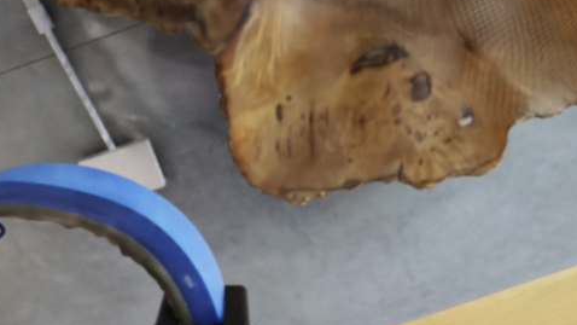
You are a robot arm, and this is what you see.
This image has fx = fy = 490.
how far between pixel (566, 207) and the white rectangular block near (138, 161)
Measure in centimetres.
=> About 24.9 cm
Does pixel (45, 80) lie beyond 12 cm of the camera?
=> Yes
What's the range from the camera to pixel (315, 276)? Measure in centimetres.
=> About 29.4 cm
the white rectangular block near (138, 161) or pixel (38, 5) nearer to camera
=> Pixel (38, 5)
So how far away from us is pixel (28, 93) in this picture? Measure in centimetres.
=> About 22.4 cm
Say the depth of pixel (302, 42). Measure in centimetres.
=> About 21.3 cm
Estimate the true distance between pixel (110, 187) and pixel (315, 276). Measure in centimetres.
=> About 19.5 cm
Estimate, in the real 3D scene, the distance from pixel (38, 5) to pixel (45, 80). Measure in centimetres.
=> About 3.6 cm
